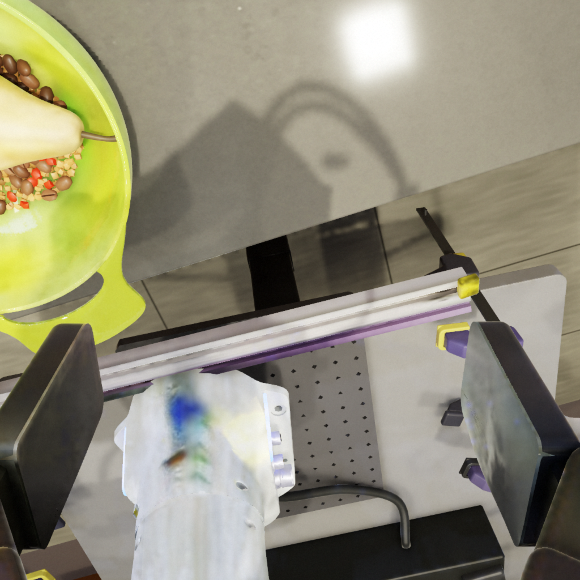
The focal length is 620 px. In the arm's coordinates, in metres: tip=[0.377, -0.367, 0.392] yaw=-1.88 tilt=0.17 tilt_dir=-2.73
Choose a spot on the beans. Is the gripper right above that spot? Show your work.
Beans: at (11, 175)
Where the gripper would land: (233, 35)
Gap right in the image ≈ -0.147 m
Gap up in the image ≈ -0.081 m
Image right, in the arm's axes = (cos(yaw), sin(yaw)) = (cos(-1.88), sin(-1.88)) = (-0.304, -0.953)
Image up, in the arm's axes = (-sin(yaw), cos(yaw)) = (0.953, -0.304)
Move = gap right × image right + gap up × image up = -0.147 × (-0.304, -0.953) + (-0.081) × (0.953, -0.304) = (-0.033, 0.165) m
Goal = tip + move = (0.377, -0.367) + (-0.033, 0.165) = (0.344, -0.202) m
Distance to move = √((-0.033)² + 0.165²) = 0.168 m
Lined up (within 0.02 m)? 0.168 ≥ 0.02, so no
